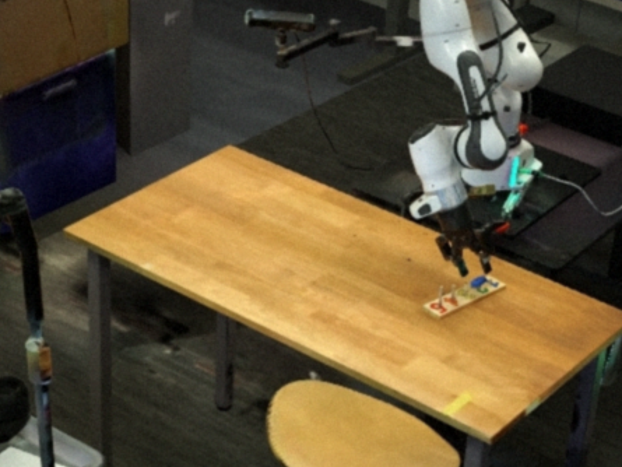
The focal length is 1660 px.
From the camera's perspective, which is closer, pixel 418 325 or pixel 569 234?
pixel 418 325

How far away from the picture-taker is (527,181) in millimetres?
4112

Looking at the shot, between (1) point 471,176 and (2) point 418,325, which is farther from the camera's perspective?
(1) point 471,176

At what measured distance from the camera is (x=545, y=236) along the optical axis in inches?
156.77

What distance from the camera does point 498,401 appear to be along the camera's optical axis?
339.2 centimetres

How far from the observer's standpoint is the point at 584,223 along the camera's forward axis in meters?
4.051

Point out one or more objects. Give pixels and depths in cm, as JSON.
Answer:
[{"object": "stool", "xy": [305, 431], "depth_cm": 320.1}, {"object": "wooden peg board", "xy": [464, 298], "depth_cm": 370.7}]

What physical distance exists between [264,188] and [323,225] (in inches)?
8.87

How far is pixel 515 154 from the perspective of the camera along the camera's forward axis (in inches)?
159.56

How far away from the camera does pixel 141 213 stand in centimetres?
398.2

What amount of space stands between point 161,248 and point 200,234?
0.112 meters

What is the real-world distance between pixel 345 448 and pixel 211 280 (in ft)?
2.302

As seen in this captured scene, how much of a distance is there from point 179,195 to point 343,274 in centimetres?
51.8

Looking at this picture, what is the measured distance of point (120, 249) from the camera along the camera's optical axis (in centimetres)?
383.3

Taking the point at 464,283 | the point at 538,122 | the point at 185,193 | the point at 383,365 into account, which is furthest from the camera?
the point at 538,122

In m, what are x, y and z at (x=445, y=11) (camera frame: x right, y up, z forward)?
(0.291, 0.480, 3.611)

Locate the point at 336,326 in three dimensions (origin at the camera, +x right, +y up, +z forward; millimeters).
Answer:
(54, -201, 3603)

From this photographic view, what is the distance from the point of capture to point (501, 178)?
13.336ft
